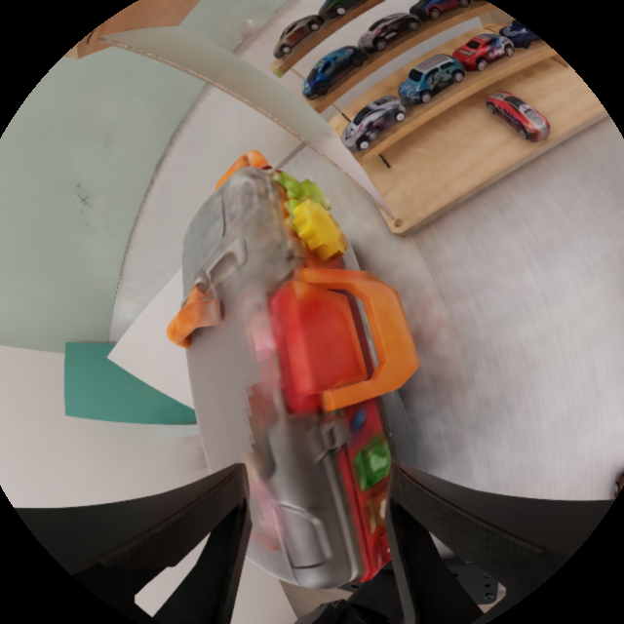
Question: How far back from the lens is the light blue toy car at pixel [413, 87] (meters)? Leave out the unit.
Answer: 0.123

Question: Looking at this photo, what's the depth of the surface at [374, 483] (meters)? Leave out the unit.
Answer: 0.092

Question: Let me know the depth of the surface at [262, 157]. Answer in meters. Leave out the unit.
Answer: 0.148

